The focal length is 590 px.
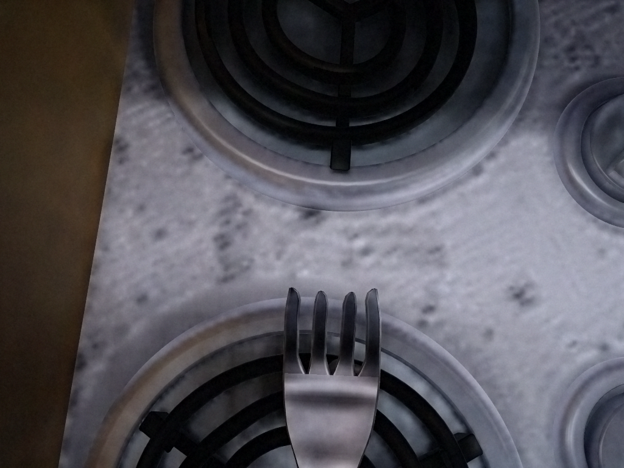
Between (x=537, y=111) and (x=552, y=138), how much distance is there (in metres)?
0.011

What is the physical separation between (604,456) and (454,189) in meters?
0.092

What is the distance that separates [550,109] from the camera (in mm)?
205

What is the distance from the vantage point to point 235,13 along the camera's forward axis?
194 mm

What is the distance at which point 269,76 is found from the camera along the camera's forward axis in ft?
0.622

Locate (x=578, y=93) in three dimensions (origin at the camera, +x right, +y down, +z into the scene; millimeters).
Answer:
(93, -49, 206)

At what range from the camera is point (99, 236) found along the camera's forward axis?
0.199m

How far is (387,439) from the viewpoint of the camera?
16.6 cm

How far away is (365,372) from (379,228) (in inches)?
2.64

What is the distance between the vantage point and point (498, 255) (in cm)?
19.5

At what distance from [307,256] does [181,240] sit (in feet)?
0.140

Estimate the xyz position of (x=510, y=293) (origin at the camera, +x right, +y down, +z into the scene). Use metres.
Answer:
(0.065, 0.019, 0.193)

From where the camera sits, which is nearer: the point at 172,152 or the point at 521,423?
the point at 521,423

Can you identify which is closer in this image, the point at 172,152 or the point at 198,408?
the point at 198,408

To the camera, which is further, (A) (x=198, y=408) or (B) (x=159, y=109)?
(B) (x=159, y=109)

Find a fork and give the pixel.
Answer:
(332, 409)

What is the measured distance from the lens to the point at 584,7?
0.700 feet

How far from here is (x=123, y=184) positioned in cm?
20.2
